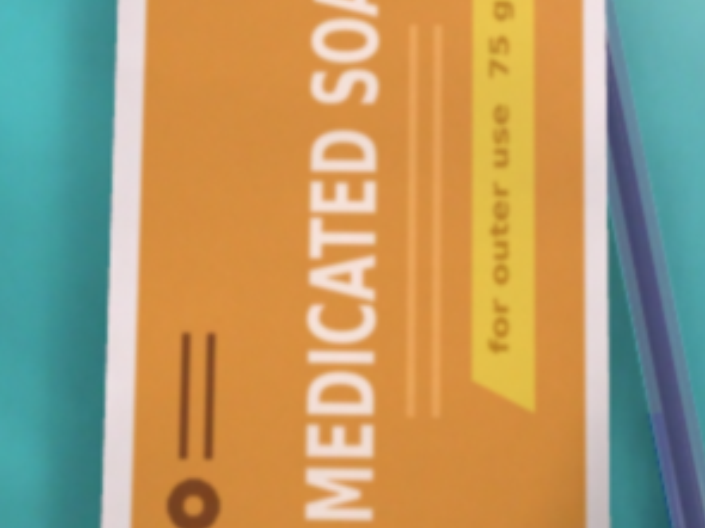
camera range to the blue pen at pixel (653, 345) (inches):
5.3
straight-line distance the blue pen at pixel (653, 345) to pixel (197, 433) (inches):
2.6
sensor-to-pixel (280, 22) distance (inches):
4.4
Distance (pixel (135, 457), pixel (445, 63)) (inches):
2.3
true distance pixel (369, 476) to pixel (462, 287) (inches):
0.9
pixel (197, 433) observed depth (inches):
4.3
